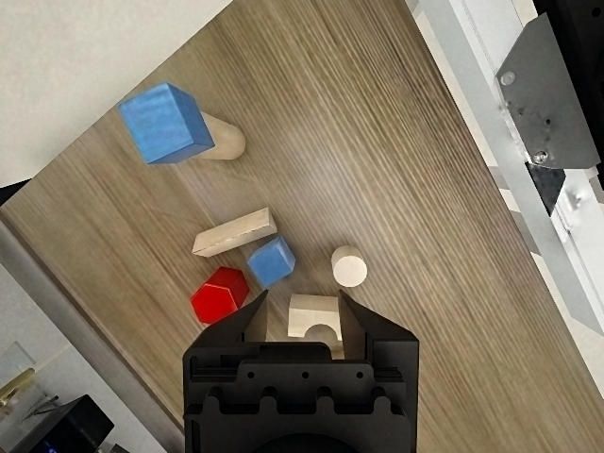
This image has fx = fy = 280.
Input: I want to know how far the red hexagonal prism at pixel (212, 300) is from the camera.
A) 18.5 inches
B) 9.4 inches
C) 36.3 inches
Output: B
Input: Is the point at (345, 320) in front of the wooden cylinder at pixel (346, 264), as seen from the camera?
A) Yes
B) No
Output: A
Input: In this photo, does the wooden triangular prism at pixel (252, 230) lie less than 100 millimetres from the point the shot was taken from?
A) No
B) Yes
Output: A
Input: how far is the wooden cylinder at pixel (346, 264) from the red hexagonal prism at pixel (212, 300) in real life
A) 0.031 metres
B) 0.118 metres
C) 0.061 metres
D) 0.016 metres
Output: B
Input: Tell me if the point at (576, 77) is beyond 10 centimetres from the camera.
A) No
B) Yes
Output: B
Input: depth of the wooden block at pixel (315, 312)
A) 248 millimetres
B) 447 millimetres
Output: A
